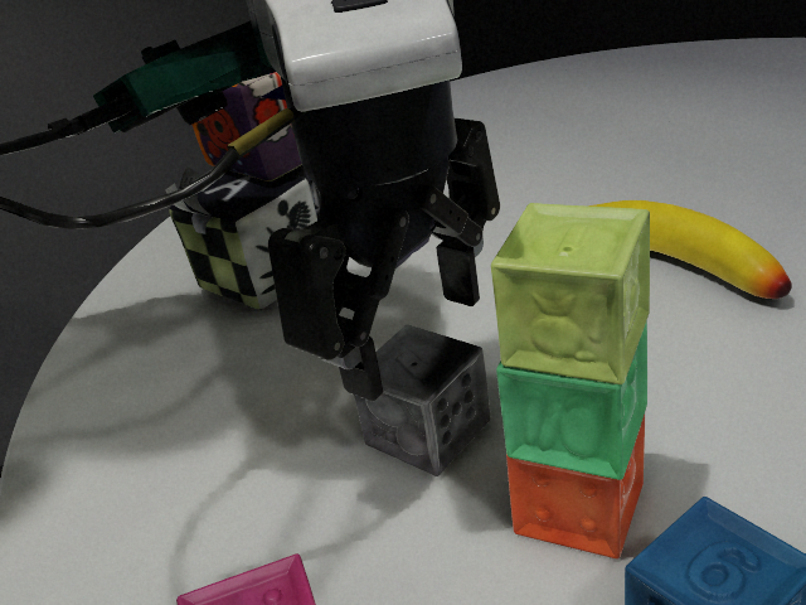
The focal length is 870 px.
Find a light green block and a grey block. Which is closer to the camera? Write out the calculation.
Light green block: at (553, 295), depth ≈ 34.7 cm
Grey block: at (435, 398), depth ≈ 45.2 cm
Comparison: 34.7 < 45.2
Closer: light green block
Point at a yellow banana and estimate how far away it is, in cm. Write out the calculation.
Location: (676, 231)
Edges: (683, 260), (703, 213)
Span in pixels = √((703 − 683)² + (260 − 213)²) = 51 px
Real span ≈ 3.5 cm
Depth = focal length × real span / span in pixels = 870 × 3.5 / 51 = 59.7 cm
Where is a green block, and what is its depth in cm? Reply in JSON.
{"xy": [576, 412], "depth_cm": 37.2}
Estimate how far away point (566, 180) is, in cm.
74.7
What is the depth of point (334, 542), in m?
0.45
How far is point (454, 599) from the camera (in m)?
0.41
